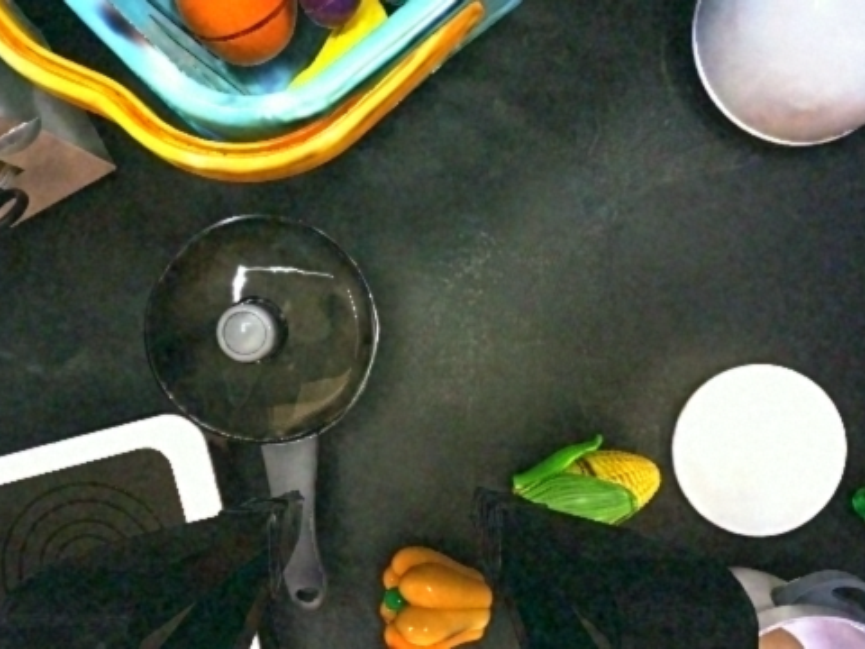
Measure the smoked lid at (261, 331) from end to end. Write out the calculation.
True span ≈ 11.9 cm
Edges: (261, 212), (261, 445)
Span in pixels = 445 - 212 = 233 px
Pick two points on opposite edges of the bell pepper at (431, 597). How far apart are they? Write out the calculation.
True span ≈ 5.9 cm
Edges: (384, 597), (491, 597)
Span in pixels = 491 - 384 = 107 px
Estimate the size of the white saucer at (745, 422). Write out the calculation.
True span ≈ 10.2 cm
Edges: (697, 511), (821, 387)
Span in pixels = √((821 - 697)² + (511 - 387)²) = 175 px
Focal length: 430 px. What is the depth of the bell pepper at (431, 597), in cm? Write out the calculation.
Distance = focal length × true span / span in pixels = 430 × 5.9 / 107 = 23.7 cm
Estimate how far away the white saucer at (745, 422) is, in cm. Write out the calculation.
Distance = focal length × true span / span in pixels = 430 × 10.2 / 175 = 25.1 cm
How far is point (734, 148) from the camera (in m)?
0.26
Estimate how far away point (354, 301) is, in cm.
21.3
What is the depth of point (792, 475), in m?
0.26
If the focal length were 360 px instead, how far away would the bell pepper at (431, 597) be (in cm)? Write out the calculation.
Distance = focal length × true span / span in pixels = 360 × 5.9 / 107 = 19.9 cm
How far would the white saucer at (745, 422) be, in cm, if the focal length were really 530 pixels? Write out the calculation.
Distance = focal length × true span / span in pixels = 530 × 10.2 / 175 = 30.9 cm
